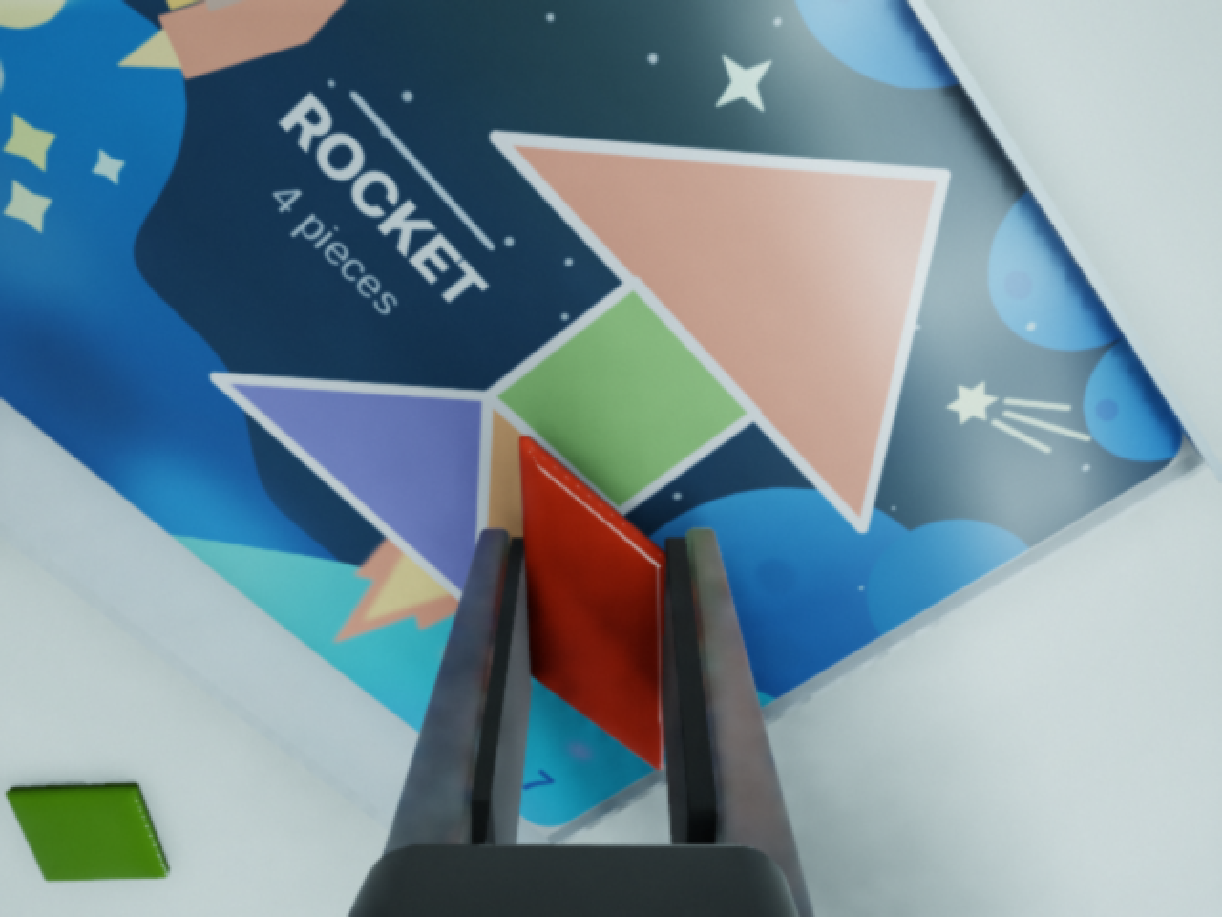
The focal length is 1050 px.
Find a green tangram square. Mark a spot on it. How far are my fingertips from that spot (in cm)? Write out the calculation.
Where the fingertips would meet: at (597, 613), depth ≈ 15.9 cm
Green tangram square: at (119, 816), depth ≈ 23.9 cm
Ahead = object depth - fingertip depth = 23.9 - 15.9 = 8.0 cm
Right of the fingertips ≈ -11.0 cm
Down from the fingertips ≈ 5.8 cm
Total distance = sqrt(ahead^2 + right^2 + down^2) = sqrt(8.0^2 + (-11.0)^2 + 5.8^2) = 14.8 cm
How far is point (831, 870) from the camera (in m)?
0.253
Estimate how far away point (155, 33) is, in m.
0.142
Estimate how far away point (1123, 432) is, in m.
0.168
